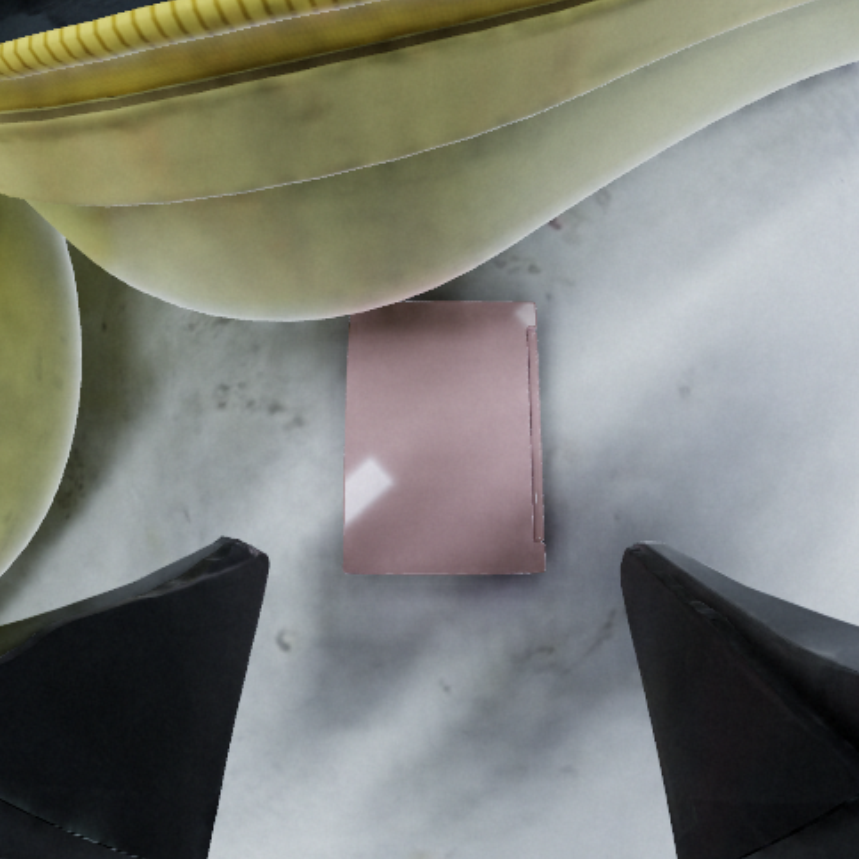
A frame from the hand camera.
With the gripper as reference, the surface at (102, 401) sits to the left.
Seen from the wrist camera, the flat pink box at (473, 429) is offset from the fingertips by eight millimetres to the right.
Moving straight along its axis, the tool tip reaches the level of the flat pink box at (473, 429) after thirty-eight millimetres.
